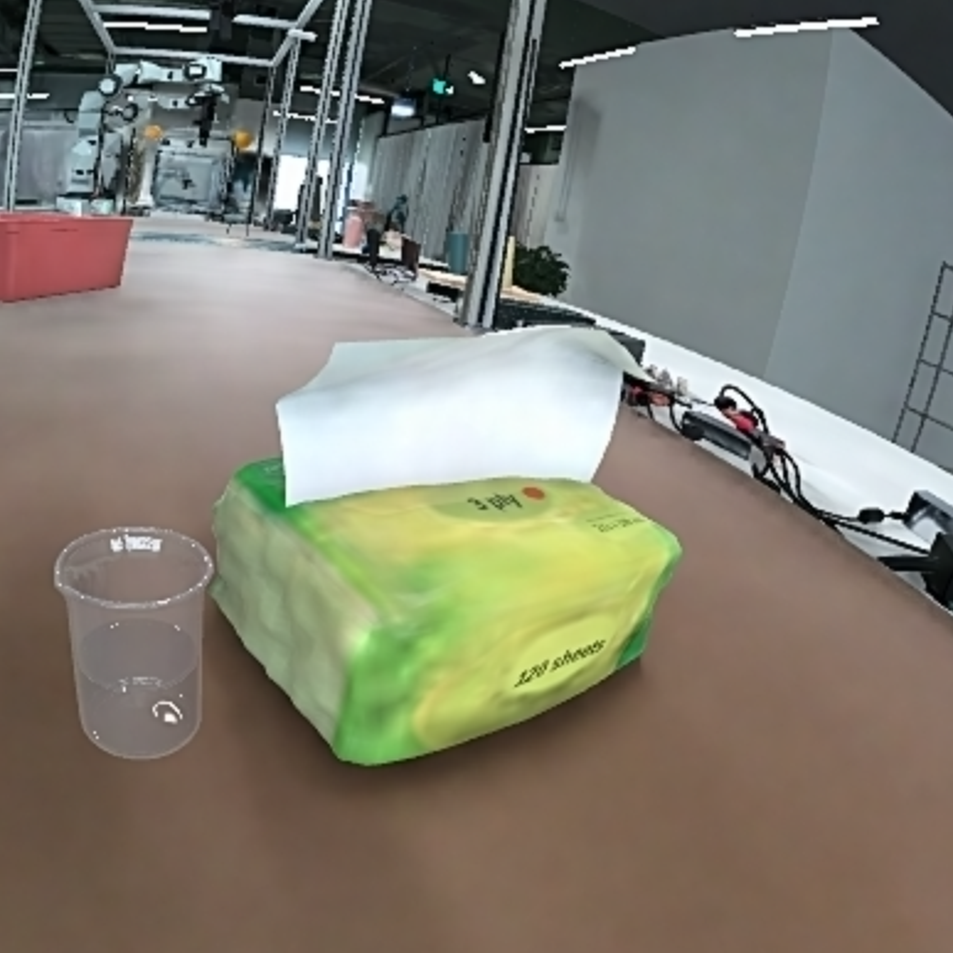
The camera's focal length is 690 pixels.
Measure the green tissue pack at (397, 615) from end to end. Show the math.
True size ≈ 14.4 cm
Opposite edges: (216, 602), (647, 635)
Size in pixels = √((647 − 216)² + (635 − 602)²) = 432 px
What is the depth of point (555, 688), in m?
0.202
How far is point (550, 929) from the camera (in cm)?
13.7
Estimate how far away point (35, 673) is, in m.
0.185
